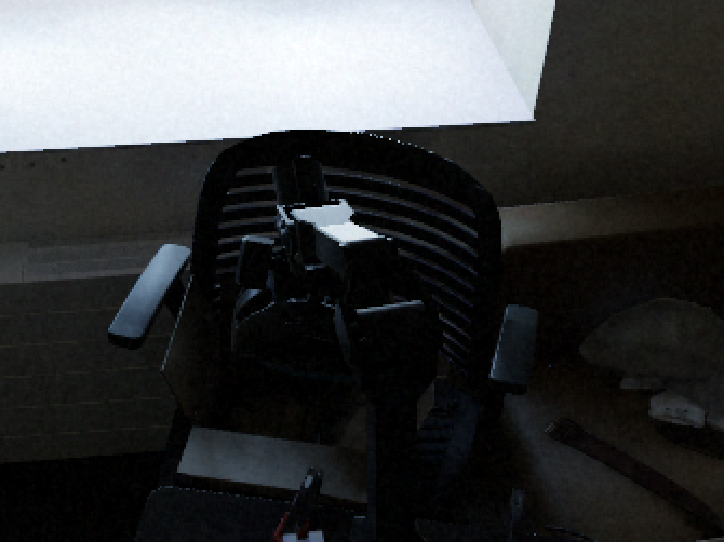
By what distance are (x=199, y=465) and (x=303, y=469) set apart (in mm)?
142

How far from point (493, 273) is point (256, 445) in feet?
1.347

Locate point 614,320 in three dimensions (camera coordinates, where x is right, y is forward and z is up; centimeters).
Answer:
(41.2, 183.9, -8.3)

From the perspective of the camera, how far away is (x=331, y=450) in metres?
1.548

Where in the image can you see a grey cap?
(668,324)

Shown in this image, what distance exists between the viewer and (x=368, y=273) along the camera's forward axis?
99.4 cm

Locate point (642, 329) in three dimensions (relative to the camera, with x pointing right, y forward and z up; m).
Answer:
(0.448, 1.798, -0.094)

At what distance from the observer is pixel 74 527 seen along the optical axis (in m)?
2.133

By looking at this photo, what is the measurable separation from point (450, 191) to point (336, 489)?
449mm

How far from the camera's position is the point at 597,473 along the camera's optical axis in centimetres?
169.9

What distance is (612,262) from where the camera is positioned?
1.821m

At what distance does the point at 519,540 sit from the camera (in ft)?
4.063

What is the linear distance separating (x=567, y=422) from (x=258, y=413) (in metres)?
0.494

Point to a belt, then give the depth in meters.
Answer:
(681, 499), 1.658 meters

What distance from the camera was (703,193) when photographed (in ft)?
6.192

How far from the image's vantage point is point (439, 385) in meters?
1.857

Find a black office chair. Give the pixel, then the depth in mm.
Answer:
(154,290), 1597 mm
